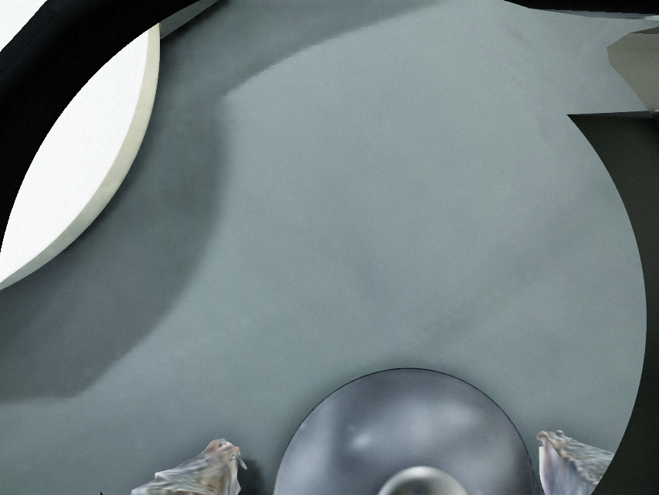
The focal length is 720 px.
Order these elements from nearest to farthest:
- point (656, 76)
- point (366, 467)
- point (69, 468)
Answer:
1. point (656, 76)
2. point (366, 467)
3. point (69, 468)

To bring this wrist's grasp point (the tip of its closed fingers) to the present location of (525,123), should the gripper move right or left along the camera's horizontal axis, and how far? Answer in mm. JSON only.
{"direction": "right", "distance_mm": 33}

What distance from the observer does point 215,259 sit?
16.9cm

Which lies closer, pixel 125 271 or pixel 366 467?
pixel 366 467

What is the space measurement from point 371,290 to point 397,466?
0.040 m

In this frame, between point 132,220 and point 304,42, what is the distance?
0.193 ft

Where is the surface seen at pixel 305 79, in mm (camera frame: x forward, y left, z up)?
(170, 6, 40)

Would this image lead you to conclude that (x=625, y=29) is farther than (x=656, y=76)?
Yes

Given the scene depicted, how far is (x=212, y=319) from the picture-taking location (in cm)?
16.8

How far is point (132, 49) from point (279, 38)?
3.4cm

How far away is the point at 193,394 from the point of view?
16.8cm

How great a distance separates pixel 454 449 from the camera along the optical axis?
0.493ft

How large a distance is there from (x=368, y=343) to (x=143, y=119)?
0.230 ft

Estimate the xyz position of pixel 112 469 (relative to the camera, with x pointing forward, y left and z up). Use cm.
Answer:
(16.8, 5.0, -5.1)

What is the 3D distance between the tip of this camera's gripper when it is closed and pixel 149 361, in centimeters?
5.9

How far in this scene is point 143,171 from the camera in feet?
0.561

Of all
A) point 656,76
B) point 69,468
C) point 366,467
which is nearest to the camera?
point 656,76

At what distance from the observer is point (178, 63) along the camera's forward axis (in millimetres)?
172

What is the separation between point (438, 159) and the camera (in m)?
0.168

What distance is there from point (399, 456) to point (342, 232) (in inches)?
2.05

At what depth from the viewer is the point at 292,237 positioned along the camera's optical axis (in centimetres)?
16.8

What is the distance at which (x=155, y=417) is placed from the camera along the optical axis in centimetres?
16.8

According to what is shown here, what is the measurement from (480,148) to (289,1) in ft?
0.188

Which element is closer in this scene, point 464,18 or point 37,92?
point 37,92

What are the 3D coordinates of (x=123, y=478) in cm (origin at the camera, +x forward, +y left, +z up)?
(16.7, 4.8, -5.4)

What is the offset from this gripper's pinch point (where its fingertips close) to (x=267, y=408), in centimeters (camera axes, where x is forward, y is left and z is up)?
(0.8, 2.8, 0.8)
